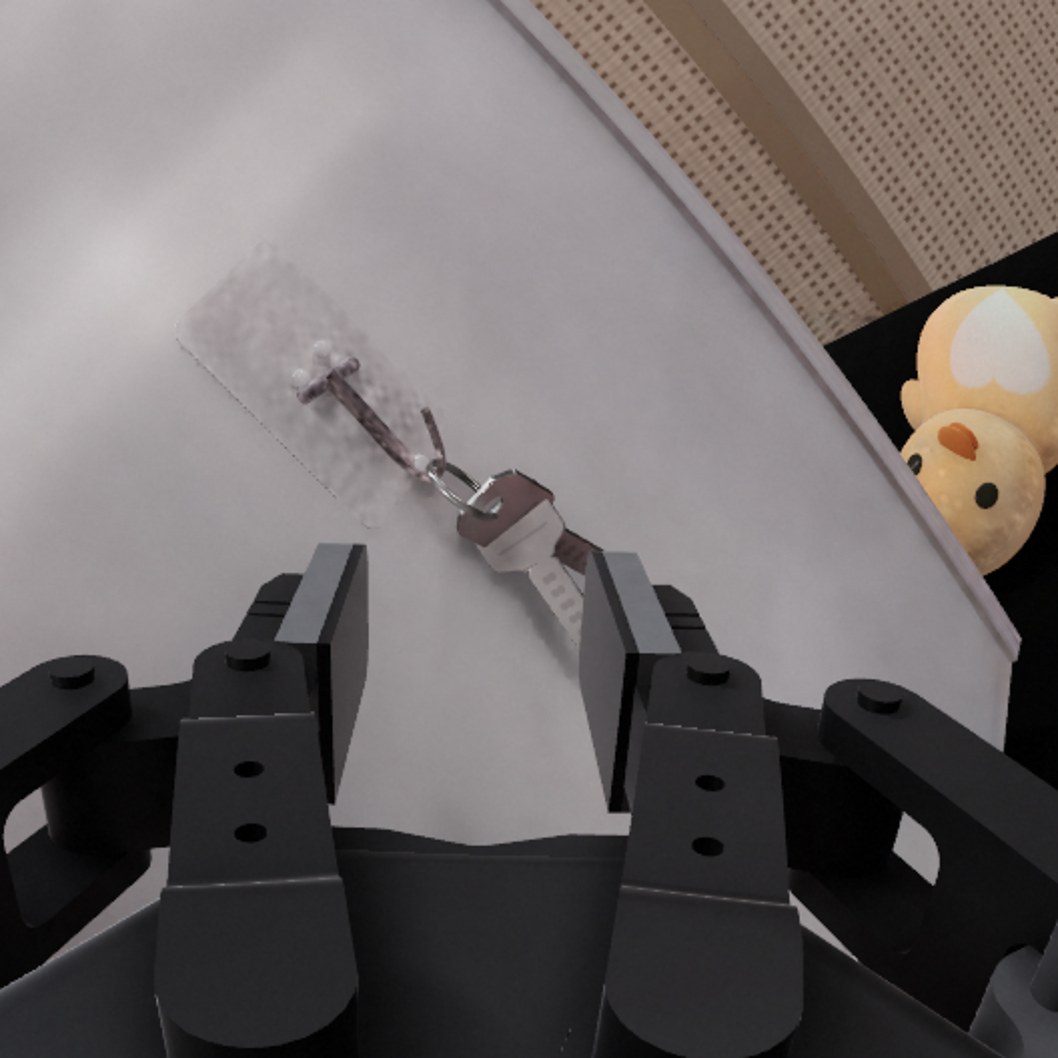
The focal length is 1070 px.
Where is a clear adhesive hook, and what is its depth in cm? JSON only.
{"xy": [303, 343], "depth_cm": 22.6}
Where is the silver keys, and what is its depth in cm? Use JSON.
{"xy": [503, 536], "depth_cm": 23.8}
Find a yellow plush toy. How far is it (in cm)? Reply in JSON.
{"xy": [972, 387], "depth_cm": 55.2}
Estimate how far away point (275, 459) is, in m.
0.215
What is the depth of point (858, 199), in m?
1.058
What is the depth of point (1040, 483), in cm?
51.9
